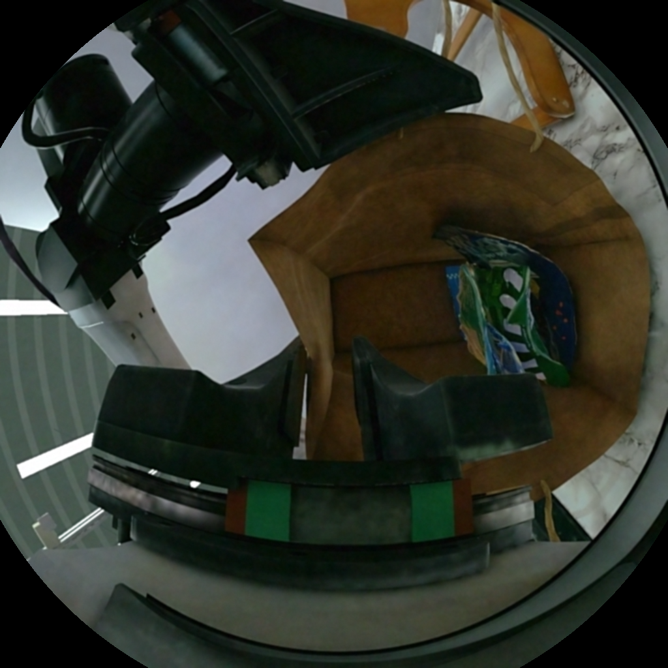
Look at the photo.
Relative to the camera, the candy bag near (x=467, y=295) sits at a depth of 24 centimeters.
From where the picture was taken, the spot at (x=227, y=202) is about 65 centimeters away.
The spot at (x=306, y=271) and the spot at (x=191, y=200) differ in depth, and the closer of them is the spot at (x=191, y=200).
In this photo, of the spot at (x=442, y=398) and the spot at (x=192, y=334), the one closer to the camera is the spot at (x=442, y=398).
